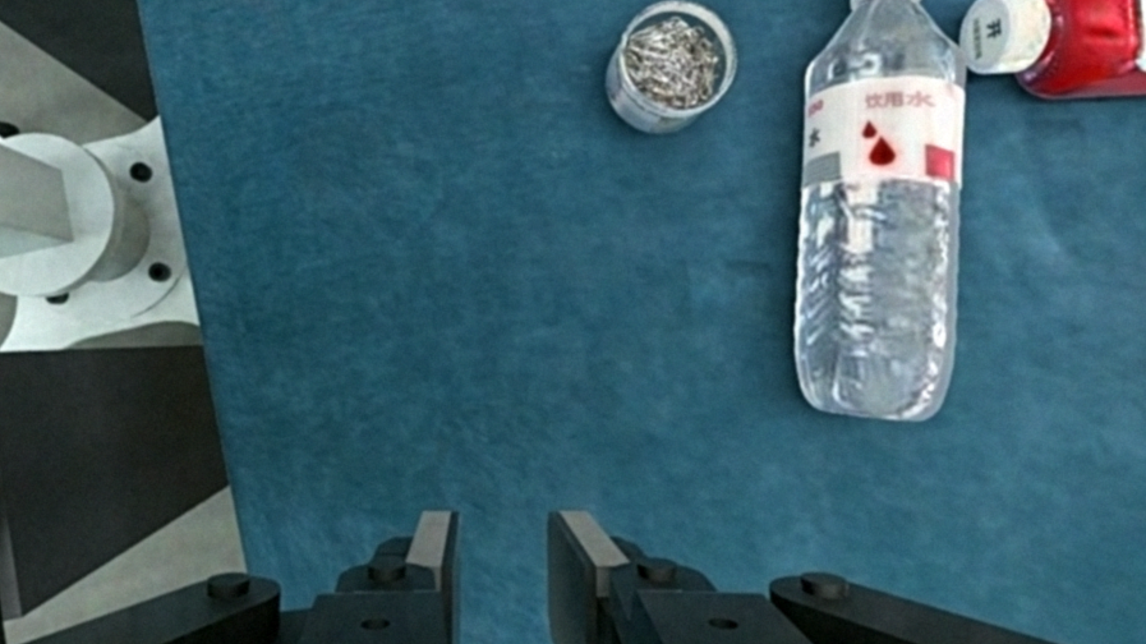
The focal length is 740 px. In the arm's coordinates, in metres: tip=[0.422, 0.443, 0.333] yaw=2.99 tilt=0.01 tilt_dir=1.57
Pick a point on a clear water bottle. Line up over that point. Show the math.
Clear water bottle: at (893, 93)
Going straight down, the gripper lands at: (477, 417)
Offset right in the picture ≈ 0.190 m
Offset up in the picture ≈ 0.152 m
Picture right, in the arm's axes = (cos(yaw), sin(yaw)) = (cos(2.99), sin(2.99)) = (-0.989, 0.151)
Picture up, in the arm's axes = (-sin(yaw), cos(yaw)) = (-0.151, -0.989)
Move = offset right × picture right + offset up × picture up = 0.190 × (-0.989, 0.151) + 0.152 × (-0.151, -0.989) = (-0.211, -0.122) m
Target = tip + move = (0.422, 0.443) + (-0.211, -0.122) = (0.211, 0.321) m
Length of the move = √((-0.211)² + (-0.122)²) = 0.244 m
Lined up already (within 0.02 m)? 0.244 ≥ 0.02, so no
